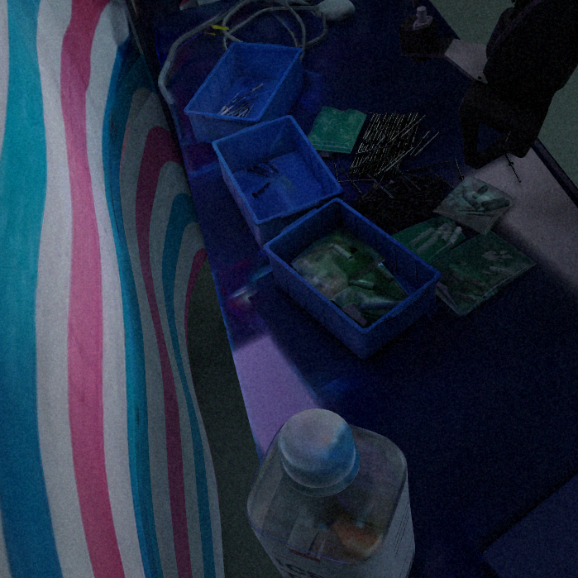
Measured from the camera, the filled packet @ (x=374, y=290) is 640 mm away.
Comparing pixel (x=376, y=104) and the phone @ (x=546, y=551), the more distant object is pixel (x=376, y=104).
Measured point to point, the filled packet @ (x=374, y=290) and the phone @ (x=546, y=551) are 262 mm apart.
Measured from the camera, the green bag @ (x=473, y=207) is 704 mm away.
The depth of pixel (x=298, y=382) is 616 mm.
